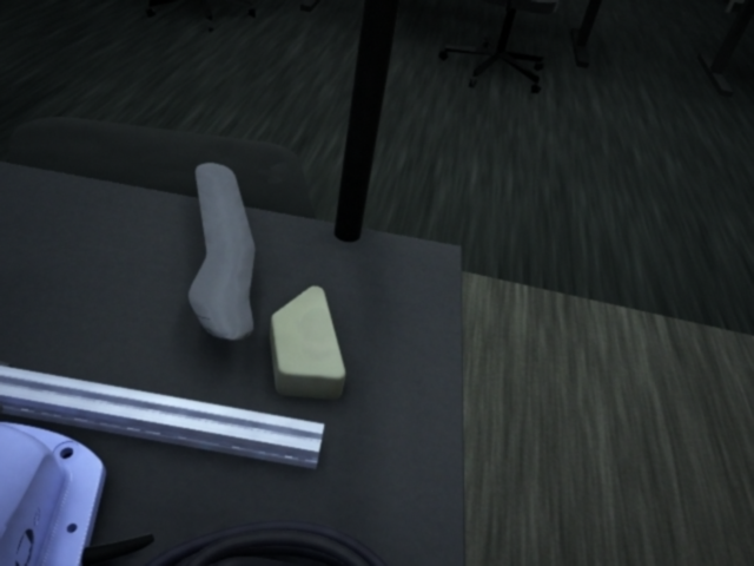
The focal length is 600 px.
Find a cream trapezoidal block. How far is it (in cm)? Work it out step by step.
Pixel: (312, 359)
Edge pixels: (271, 349), (336, 341)
Span in the image = √((336 − 271)² + (349 − 341)²) = 65 px
Physical span ≈ 5.6 cm
Distance = focal length × physical span ÷ span in the image = 600 × 5.6 ÷ 65 = 51.7 cm
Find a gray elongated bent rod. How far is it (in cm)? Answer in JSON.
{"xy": [229, 237], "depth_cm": 56.1}
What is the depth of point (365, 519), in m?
0.43
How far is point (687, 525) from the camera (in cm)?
150.2
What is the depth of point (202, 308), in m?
0.49
